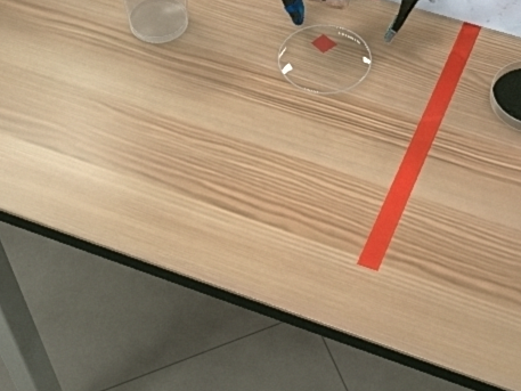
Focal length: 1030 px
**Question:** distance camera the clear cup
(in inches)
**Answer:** 40.5 inches

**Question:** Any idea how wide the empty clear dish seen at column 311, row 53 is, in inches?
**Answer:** 3.8 inches

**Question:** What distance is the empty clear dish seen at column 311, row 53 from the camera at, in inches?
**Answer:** 41.9 inches

